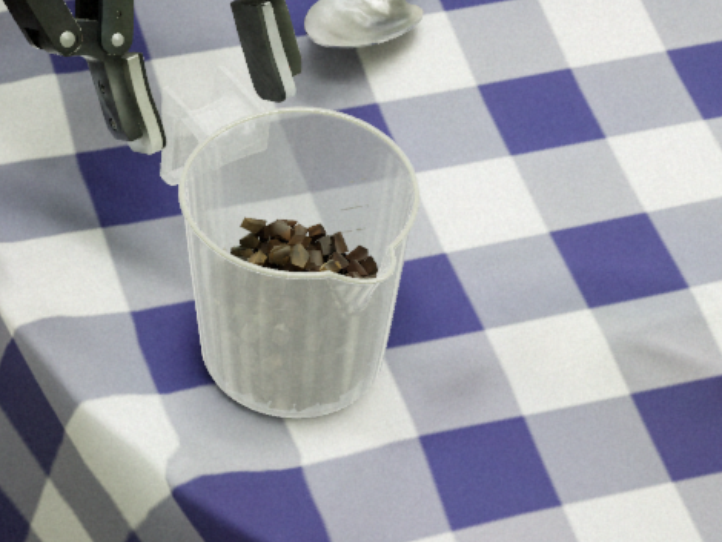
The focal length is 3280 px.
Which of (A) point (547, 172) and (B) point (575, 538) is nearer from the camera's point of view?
(B) point (575, 538)

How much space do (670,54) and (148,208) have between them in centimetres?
23.1

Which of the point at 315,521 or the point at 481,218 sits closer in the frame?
the point at 315,521

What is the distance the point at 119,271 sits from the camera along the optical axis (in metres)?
1.227

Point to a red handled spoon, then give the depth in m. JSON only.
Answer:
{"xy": [355, 26], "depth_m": 1.327}

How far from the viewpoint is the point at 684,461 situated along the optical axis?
1.176 m

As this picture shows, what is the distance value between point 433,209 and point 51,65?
0.169 meters

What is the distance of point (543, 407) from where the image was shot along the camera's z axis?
1191 millimetres

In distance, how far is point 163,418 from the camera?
3.856 feet

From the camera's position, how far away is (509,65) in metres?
1.321

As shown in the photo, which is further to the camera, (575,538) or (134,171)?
(134,171)

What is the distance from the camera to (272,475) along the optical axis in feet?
3.807

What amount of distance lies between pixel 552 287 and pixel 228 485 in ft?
0.524

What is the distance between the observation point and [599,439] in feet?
3.875

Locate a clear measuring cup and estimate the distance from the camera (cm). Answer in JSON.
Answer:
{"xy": [300, 166], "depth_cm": 118.4}

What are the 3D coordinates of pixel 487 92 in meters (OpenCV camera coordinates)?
(0.051, -0.071, 1.309)

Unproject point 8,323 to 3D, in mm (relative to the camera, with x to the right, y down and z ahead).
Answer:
(-130, 19, 1207)

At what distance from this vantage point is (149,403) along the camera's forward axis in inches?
46.47
